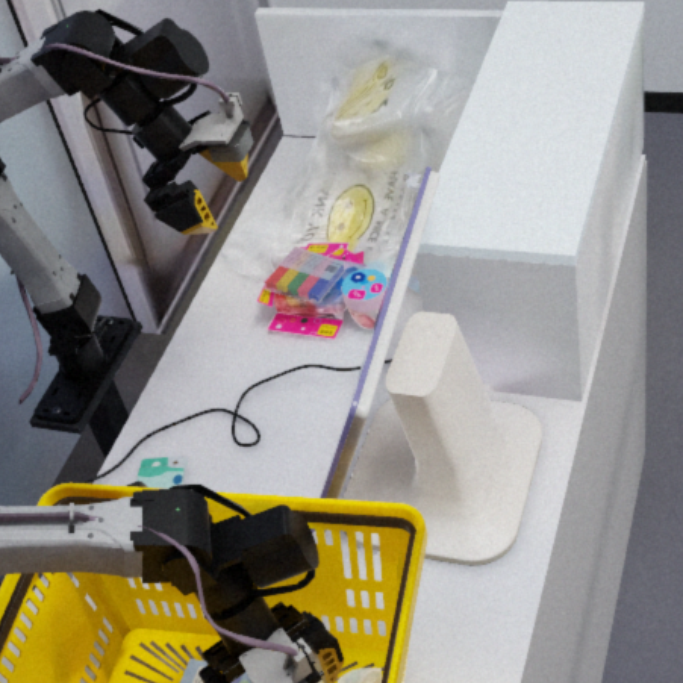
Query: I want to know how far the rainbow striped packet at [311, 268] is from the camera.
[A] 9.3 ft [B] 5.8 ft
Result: B
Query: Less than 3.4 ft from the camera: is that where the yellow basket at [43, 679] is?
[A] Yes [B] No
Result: B
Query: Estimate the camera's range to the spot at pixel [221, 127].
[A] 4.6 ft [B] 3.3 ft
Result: A
